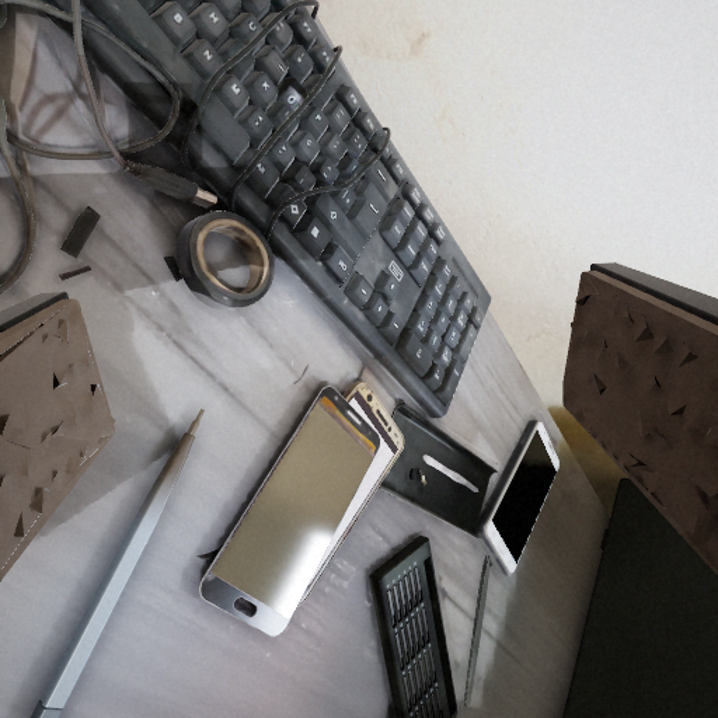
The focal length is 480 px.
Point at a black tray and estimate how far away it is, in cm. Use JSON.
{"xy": [417, 431], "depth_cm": 38.4}
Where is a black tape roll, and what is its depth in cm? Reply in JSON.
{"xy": [188, 254], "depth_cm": 24.1}
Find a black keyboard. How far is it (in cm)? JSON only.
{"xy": [363, 227], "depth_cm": 31.2}
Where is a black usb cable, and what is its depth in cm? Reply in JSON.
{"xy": [184, 194], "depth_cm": 24.3}
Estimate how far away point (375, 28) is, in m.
0.40
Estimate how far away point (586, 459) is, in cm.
73.3
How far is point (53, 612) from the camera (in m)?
0.21
